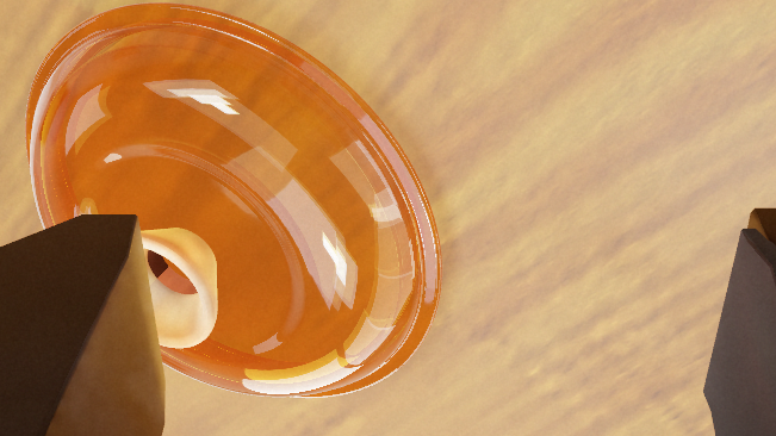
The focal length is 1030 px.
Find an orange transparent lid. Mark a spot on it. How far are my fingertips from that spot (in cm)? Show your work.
Where the fingertips would meet: pixel (435, 285), depth: about 9.4 cm
Orange transparent lid: pixel (128, 118), depth: about 17.3 cm
Ahead = object depth - fingertip depth = 17.3 - 9.4 = 7.9 cm
Right of the fingertips: about -5.1 cm
Down from the fingertips: about -1.2 cm
Distance = sqrt(ahead^2 + right^2 + down^2) = sqrt(7.9^2 + (-5.1)^2 + (-1.2)^2) = 9.5 cm
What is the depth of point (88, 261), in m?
0.08
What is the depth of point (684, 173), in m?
0.16
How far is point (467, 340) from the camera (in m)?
0.19
